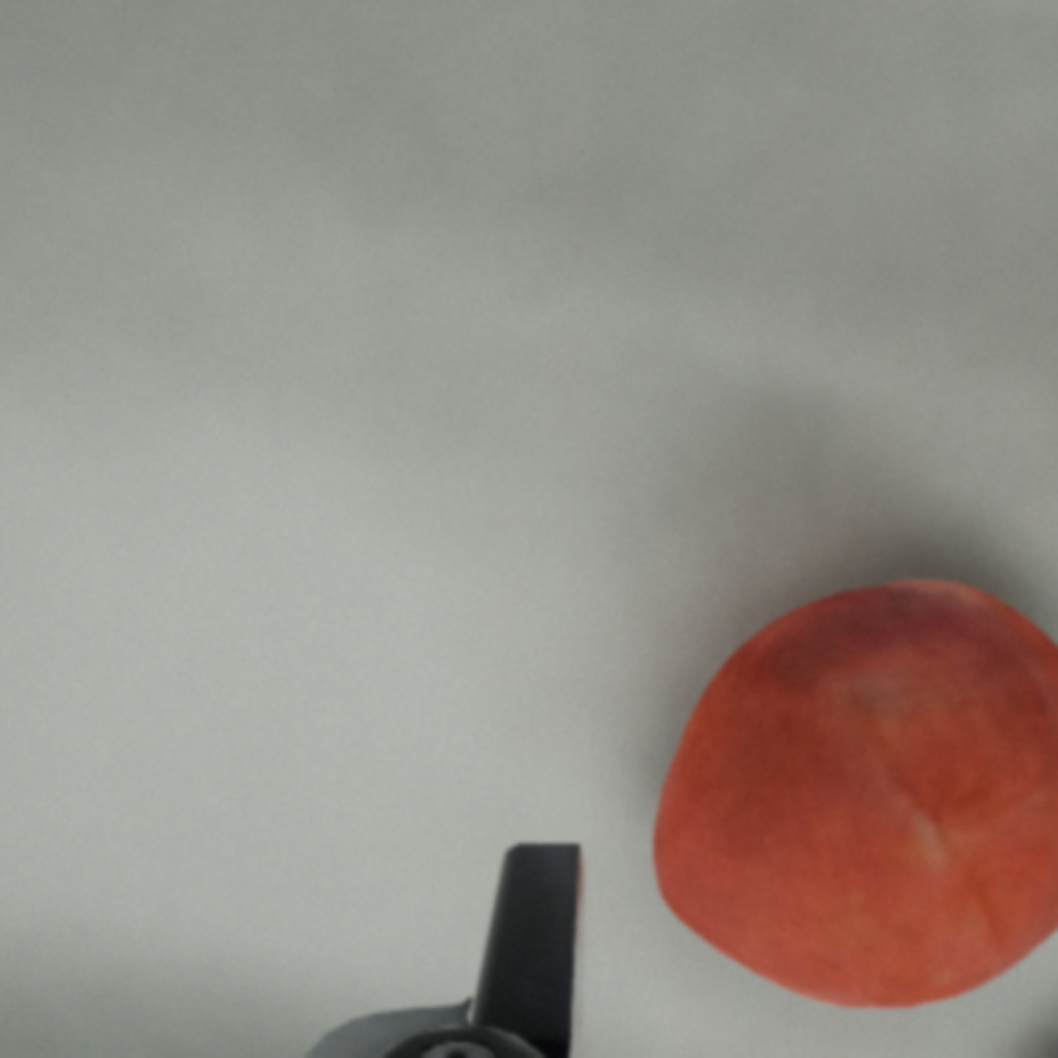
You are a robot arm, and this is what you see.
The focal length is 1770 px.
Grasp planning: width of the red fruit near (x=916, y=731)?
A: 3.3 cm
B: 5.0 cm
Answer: B
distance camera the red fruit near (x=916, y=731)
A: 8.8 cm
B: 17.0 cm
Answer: B
